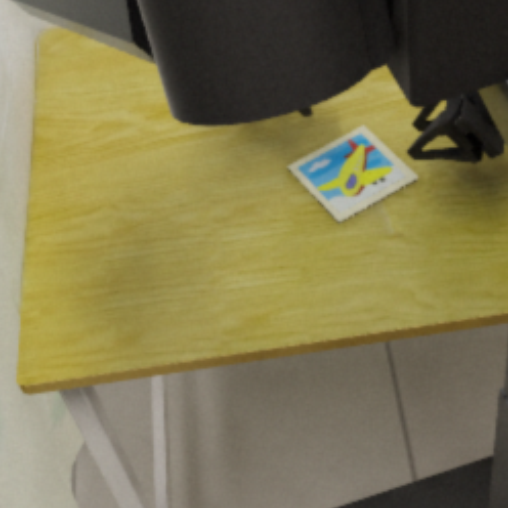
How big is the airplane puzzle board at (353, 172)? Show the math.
Physical size ≈ 11.1 cm
Edges: (311, 196), (391, 151)
Apparent size = √((391 − 311)² + (196 − 151)²) = 92 px
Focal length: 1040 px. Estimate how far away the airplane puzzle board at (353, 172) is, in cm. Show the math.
Distance from the camera = focal length × physical size ÷ apparent size = 1040 × 11.1 ÷ 92 = 125.5 cm
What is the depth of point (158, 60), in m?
0.562
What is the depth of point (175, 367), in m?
1.088
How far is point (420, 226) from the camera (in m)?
1.141
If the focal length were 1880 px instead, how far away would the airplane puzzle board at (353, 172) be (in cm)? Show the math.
Distance from the camera = focal length × physical size ÷ apparent size = 1880 × 11.1 ÷ 92 = 226.8 cm
